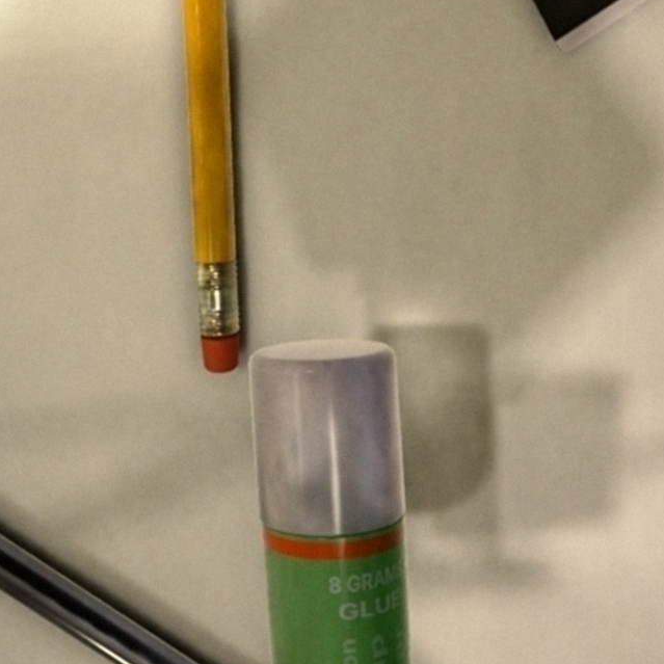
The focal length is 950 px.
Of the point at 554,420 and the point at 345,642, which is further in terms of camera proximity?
the point at 554,420

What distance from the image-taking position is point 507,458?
0.187 metres

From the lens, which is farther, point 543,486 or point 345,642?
point 543,486

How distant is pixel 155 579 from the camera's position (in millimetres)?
192

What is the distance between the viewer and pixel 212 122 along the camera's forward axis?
16.4 centimetres

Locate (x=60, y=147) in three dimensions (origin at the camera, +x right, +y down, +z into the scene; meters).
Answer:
(-0.050, -0.034, 0.172)

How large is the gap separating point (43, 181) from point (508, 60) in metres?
0.089

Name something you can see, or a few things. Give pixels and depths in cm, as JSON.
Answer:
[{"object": "yellow pencil", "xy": [219, 275], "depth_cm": 17.1}, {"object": "pen", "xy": [76, 617], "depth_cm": 18.5}]

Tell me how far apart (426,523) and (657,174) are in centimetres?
8.0

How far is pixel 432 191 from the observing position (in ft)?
0.575

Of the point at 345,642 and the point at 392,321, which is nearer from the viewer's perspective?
the point at 345,642

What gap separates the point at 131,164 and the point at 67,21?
28 mm

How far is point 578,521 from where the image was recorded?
7.51 inches

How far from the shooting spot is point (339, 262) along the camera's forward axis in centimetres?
17.8

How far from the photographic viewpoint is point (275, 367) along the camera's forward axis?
0.408ft

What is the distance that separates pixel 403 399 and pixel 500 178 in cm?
4.6

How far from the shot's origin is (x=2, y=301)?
0.179 m

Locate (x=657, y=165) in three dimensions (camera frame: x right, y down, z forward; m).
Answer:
(0.060, -0.031, 0.175)
